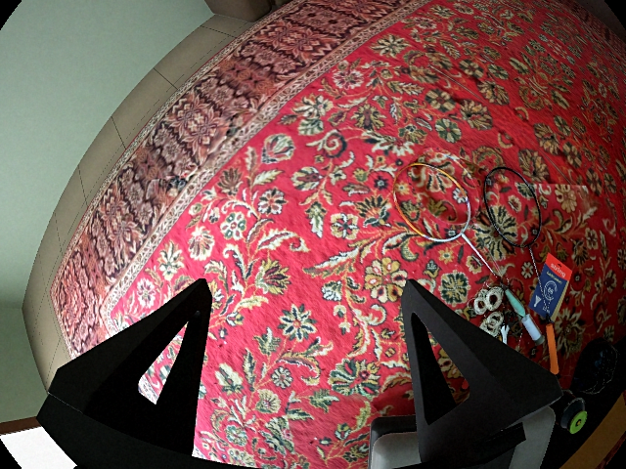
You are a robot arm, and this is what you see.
Comparing the blue string packet at 554,280 with pixel 194,364, the nearer to the camera is pixel 194,364.
Comparing the white string coils at 500,319 with pixel 423,345, the nearer to the camera is pixel 423,345.
Comparing pixel 156,342 with pixel 196,369, the nearer to the camera is pixel 156,342.
Comparing pixel 413,332 with pixel 190,465, the nearer to the camera is pixel 190,465.
Pixel 204,302 appears at a camera distance of four inches.
